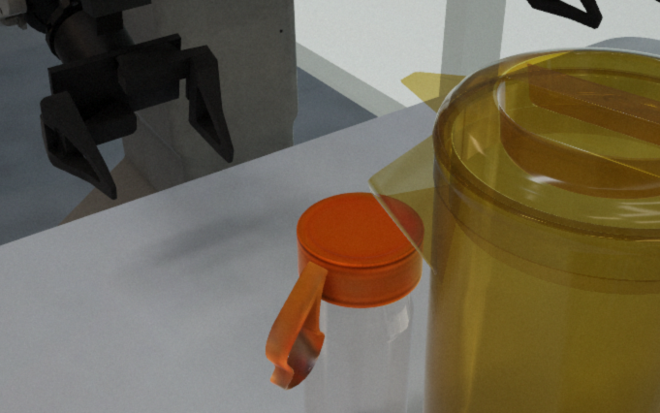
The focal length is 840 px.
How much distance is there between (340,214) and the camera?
0.46 meters

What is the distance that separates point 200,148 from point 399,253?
0.68 meters

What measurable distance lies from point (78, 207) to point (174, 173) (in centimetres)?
39.9

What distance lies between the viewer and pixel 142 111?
1.11 m

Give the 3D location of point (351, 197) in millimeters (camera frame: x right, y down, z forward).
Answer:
(12, -5, 472)

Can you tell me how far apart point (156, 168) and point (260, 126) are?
0.578 feet

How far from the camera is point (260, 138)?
1113mm

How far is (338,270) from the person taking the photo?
424mm

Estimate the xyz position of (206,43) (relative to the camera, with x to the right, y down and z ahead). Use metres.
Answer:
(-0.147, -0.195, 1.003)

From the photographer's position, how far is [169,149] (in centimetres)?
110.0

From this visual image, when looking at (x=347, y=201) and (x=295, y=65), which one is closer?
(x=347, y=201)

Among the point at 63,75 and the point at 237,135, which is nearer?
the point at 63,75

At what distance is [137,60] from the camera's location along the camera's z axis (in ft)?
2.03

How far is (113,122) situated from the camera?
2.095ft

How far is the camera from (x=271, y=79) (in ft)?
3.54

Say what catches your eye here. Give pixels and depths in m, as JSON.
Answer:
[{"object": "yellow jug lid", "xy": [556, 128], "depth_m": 0.371}, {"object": "orange cup lid", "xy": [334, 244], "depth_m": 0.435}]

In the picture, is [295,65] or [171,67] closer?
[171,67]
